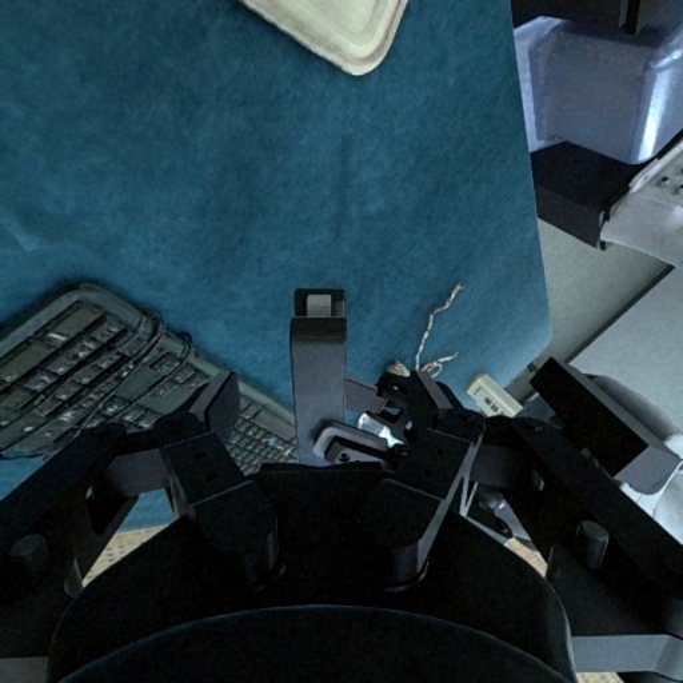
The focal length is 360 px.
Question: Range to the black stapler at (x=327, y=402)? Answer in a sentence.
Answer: From where the picture was taken, the black stapler at (x=327, y=402) is about 0.185 meters away.

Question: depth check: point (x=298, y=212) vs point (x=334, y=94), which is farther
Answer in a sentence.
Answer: In terms of distance to the camera, between point (x=298, y=212) and point (x=334, y=94) the larger belongs to point (x=298, y=212).

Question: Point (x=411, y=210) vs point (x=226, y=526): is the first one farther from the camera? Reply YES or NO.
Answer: YES

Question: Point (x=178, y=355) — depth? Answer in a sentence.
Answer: The distance from the camera to point (x=178, y=355) is 0.316 meters.

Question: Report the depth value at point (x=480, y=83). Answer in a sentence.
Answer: Judging by eye, point (x=480, y=83) is 0.322 meters from the camera.

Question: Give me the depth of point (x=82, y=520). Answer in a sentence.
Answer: Point (x=82, y=520) sits 0.085 meters from the camera.

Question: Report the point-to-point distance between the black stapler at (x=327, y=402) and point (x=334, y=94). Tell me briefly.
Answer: Straight-line distance, the black stapler at (x=327, y=402) to point (x=334, y=94): 0.223 meters.

